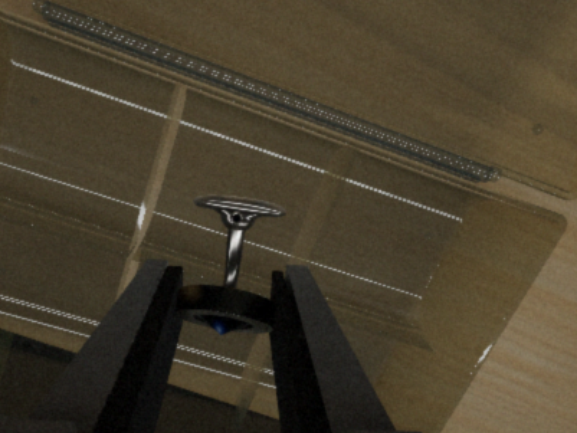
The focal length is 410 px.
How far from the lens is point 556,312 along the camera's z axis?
0.19m

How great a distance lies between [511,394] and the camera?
0.20 metres

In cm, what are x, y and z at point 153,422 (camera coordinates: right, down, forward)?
(-1.8, 2.7, 5.1)

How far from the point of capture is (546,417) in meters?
0.21

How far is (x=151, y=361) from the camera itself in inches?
1.91

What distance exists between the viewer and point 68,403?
1.52 inches

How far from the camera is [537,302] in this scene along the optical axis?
0.620ft

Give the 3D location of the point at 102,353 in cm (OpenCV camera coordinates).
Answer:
(-2.3, 1.7, 4.7)

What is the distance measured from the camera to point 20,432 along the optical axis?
0.03 m

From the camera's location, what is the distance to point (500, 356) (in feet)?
0.64

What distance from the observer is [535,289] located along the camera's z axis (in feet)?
0.61
